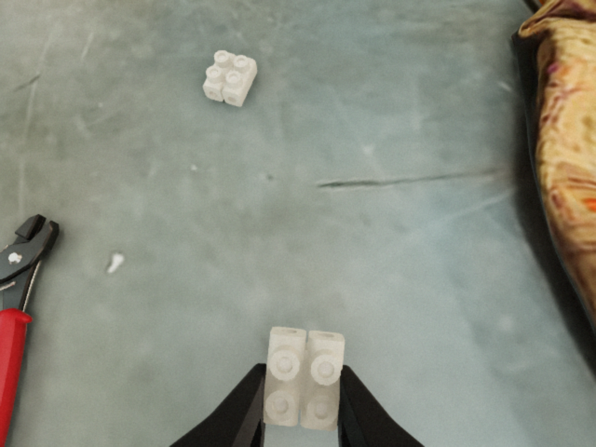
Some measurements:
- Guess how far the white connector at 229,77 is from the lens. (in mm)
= 190
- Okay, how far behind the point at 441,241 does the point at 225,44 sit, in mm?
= 42
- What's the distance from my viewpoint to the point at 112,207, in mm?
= 184
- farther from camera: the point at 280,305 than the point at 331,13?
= no
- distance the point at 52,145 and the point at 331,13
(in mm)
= 173
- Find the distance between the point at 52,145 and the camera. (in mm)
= 196
